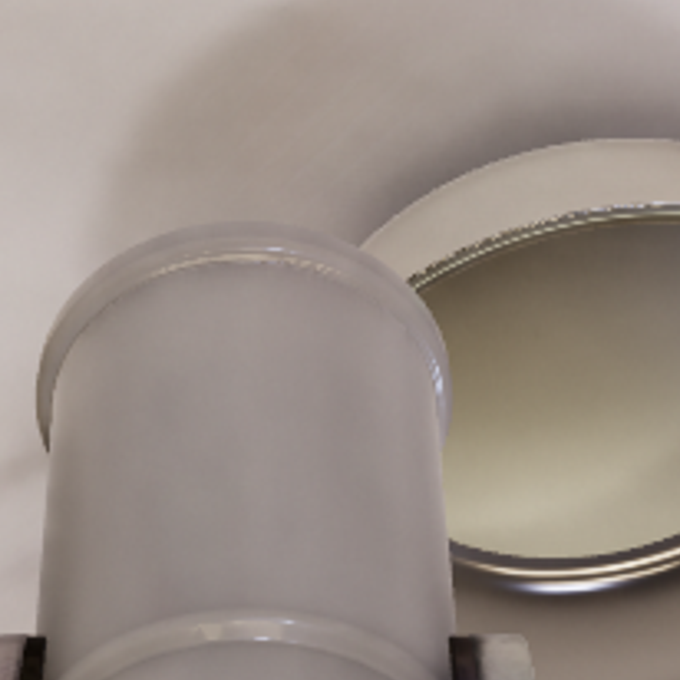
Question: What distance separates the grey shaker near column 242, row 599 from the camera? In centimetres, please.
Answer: 12.1cm

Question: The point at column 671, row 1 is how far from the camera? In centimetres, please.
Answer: 20.6cm

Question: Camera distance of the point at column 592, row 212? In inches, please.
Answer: 7.6in

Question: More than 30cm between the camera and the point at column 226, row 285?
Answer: no

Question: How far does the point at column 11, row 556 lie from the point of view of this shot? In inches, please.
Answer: 10.4in

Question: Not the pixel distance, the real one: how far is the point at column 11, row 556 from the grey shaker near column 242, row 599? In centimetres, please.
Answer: 15.1cm

